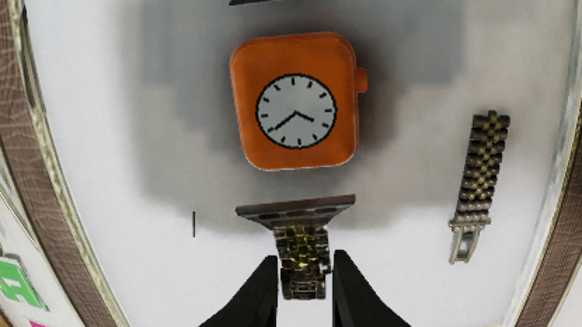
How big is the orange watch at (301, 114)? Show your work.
True span ≈ 3.9 cm
Edges: (295, 33), (306, 168)
Span in pixels = √((306 - 295)² + (168 - 33)²) = 135 px
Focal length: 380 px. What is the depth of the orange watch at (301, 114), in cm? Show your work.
Depth = focal length · true span / span in pixels = 380 · 3.9 / 135 = 11.0 cm
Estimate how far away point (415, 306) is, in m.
0.152
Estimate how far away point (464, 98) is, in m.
0.116
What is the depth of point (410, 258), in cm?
14.1
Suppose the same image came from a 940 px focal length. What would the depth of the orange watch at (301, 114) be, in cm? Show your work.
Depth = focal length · true span / span in pixels = 940 · 3.9 / 135 = 27.2 cm
